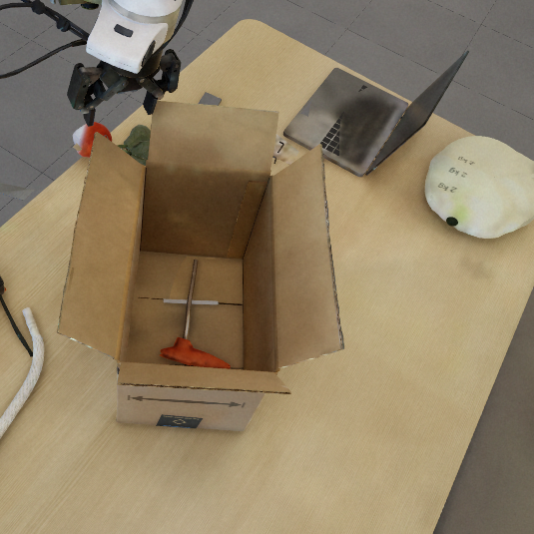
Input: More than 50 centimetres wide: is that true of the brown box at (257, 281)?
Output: no
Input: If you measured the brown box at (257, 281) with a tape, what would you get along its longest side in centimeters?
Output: 50 centimetres
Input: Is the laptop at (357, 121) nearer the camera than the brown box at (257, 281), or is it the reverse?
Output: the brown box
